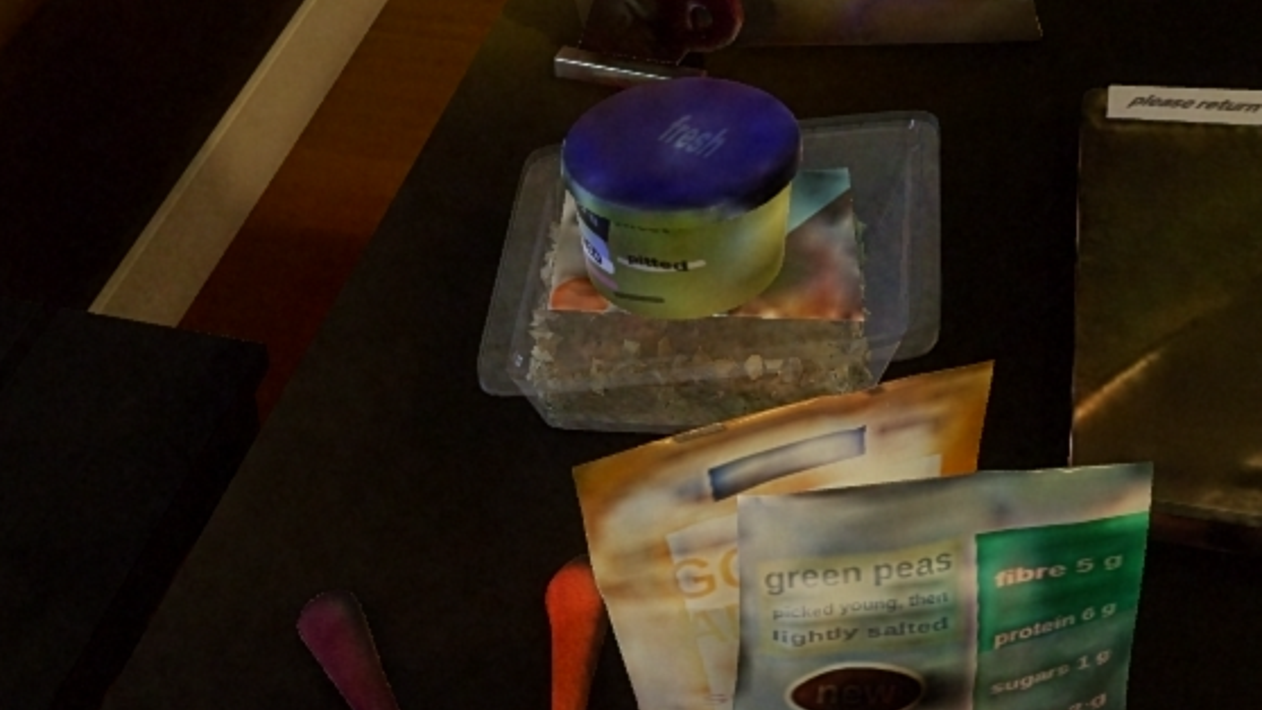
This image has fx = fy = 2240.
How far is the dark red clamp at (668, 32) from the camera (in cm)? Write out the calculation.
Real span ≈ 7.5 cm
Opposite edges: (588, 17), (730, 44)
Span in pixels = √((730 - 588)² + (44 - 17)²) = 145 px
Depth = focal length × real span / span in pixels = 2240 × 7.5 / 145 = 115.9 cm
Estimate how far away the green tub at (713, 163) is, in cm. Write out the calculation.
Real span ≈ 9.7 cm
Opposite edges: (560, 152), (802, 152)
Span in pixels = 802 - 560 = 242 px
Depth = focal length × real span / span in pixels = 2240 × 9.7 / 242 = 89.8 cm
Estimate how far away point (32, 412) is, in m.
1.45
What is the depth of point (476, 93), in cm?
116.7
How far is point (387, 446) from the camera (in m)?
0.96
